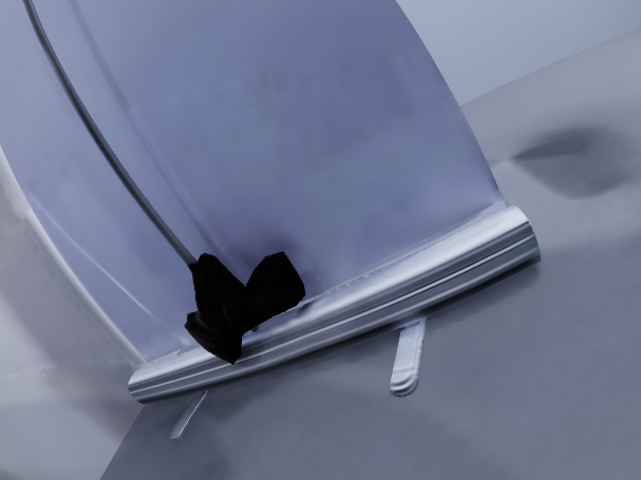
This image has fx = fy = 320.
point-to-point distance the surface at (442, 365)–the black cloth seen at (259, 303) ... 258 millimetres
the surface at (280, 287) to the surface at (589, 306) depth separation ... 170 millimetres
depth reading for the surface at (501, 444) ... 224 millimetres
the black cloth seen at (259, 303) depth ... 444 millimetres
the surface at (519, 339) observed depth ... 311 millimetres
